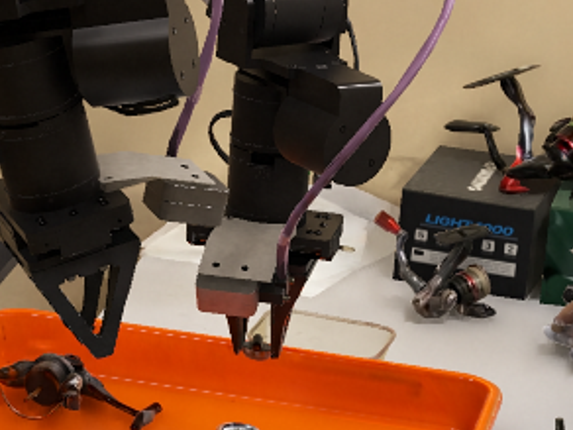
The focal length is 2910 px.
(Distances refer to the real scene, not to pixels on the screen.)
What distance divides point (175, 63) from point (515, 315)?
0.878 metres

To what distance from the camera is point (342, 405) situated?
2216 millimetres

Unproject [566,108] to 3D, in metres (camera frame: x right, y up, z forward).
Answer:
(0.250, 0.095, 2.617)

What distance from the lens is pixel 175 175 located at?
5.644 ft

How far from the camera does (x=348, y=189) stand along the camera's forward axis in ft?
8.768

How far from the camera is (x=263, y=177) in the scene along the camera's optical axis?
6.583 ft

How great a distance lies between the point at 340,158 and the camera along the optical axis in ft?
6.197

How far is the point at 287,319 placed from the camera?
2.072 meters

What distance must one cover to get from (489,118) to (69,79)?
3.281 feet

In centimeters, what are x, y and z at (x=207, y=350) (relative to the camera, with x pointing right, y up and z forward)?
(-6.1, -10.4, 223.2)

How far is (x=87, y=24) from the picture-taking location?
1.654m

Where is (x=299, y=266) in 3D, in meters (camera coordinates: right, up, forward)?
(0.009, -0.035, 2.016)

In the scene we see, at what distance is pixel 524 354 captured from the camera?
7.810 ft

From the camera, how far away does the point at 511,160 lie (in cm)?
260.2
